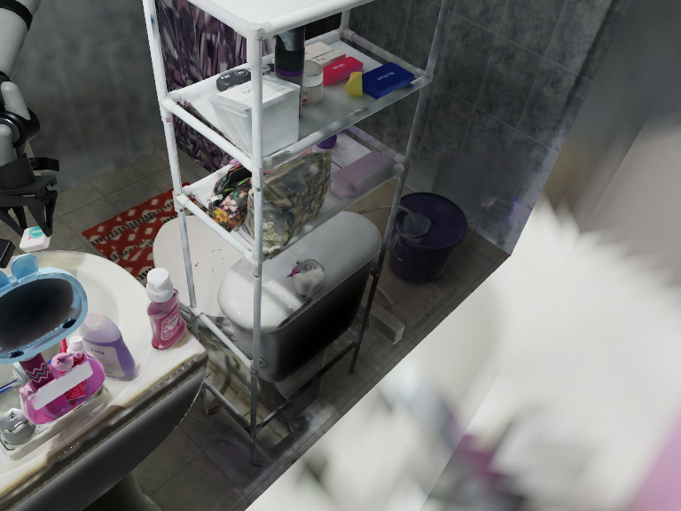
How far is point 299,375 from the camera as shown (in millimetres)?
1668

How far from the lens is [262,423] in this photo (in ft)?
5.265

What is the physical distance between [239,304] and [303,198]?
0.339m

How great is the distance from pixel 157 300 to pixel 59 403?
21.0 cm

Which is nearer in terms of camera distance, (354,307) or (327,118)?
(327,118)

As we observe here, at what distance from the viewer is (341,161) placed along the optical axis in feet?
4.099

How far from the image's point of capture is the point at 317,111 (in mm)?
1018

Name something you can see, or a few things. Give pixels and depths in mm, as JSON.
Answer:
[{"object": "purple bucket", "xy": [422, 259], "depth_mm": 2180}, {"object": "white ceramic sink", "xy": [89, 488], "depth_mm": 1020}, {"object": "white rack", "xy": [265, 23], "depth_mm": 719}, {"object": "faucet handle", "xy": [18, 425], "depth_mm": 886}, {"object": "pink mouthwash bottle", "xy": [161, 335], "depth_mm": 1021}, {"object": "blue rabbit ear mirror", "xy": [60, 301], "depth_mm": 732}]

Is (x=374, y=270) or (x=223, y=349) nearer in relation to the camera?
(x=374, y=270)

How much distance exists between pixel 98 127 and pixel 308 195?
1.721 m

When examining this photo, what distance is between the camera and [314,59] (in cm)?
109.9

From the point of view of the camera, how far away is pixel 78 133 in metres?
2.374

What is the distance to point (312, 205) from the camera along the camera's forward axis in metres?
1.089

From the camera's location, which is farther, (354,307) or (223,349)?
(223,349)

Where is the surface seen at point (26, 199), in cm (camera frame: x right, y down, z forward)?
(-52.0, -9.3, 95.6)

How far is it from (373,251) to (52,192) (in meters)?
0.737

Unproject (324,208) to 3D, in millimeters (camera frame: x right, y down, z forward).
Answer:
(-33, -97, 1165)

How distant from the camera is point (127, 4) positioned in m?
2.206
